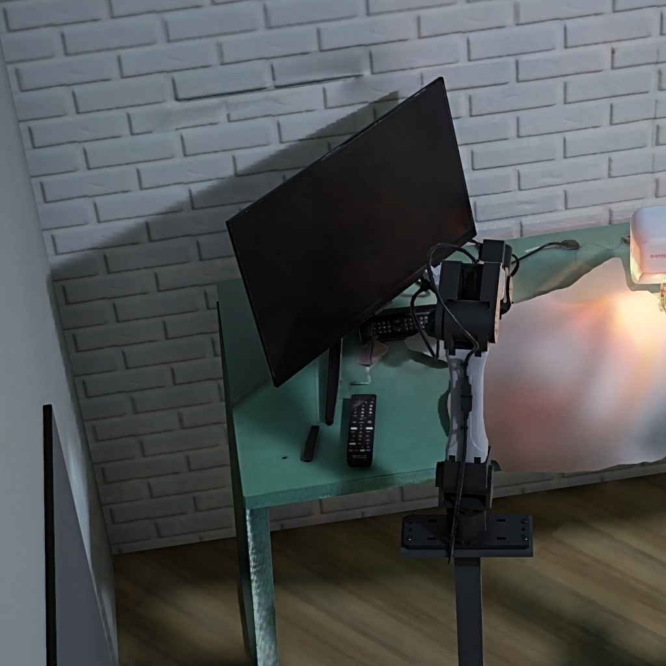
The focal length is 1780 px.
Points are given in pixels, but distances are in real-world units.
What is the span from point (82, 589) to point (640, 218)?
3.737ft

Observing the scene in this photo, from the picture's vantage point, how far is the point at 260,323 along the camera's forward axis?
9.734ft

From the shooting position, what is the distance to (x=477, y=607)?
293.3 cm

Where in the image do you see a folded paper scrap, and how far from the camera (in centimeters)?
(372, 354), 324.4 centimeters

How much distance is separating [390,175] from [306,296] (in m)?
0.272

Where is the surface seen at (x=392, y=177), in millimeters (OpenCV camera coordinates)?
(104, -272, 3124)

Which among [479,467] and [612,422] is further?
[612,422]

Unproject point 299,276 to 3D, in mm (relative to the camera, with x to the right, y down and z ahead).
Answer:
(-57, -95, 3010)

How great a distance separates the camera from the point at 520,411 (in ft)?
10.034

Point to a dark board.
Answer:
[64,611]

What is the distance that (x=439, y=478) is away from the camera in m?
2.792

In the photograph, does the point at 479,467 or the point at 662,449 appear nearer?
the point at 479,467

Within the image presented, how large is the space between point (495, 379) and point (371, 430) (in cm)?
24.3

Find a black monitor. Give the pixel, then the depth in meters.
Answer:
(332, 235), 3.046 meters

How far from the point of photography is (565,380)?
10.105 ft

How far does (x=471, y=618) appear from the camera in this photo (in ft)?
9.678

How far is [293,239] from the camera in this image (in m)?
2.980

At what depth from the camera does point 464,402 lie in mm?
2705

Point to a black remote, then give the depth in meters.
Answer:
(361,414), 3.091 meters

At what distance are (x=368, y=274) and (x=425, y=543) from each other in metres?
0.537

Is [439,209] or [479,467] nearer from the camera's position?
[479,467]
